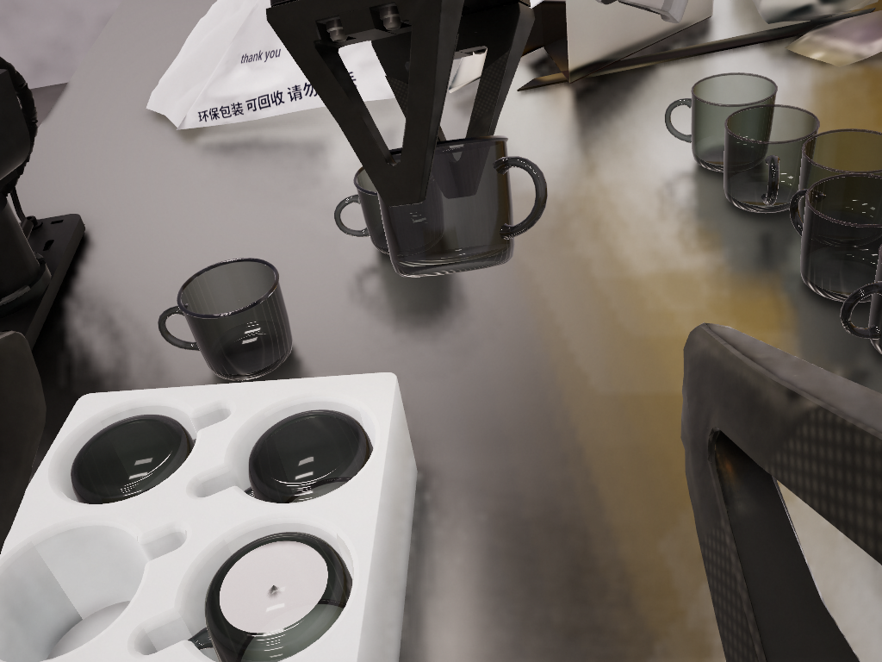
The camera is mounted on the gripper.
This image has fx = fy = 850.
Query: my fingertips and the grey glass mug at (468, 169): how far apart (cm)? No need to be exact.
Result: 21 cm
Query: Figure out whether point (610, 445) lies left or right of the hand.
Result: Right
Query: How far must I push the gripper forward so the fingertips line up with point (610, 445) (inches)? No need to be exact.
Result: 8 in
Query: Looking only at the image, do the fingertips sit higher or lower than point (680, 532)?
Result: Higher
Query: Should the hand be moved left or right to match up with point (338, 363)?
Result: Left
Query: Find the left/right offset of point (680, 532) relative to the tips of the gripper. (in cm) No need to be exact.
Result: Right 11 cm
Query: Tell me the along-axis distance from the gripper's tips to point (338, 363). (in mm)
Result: 289 mm
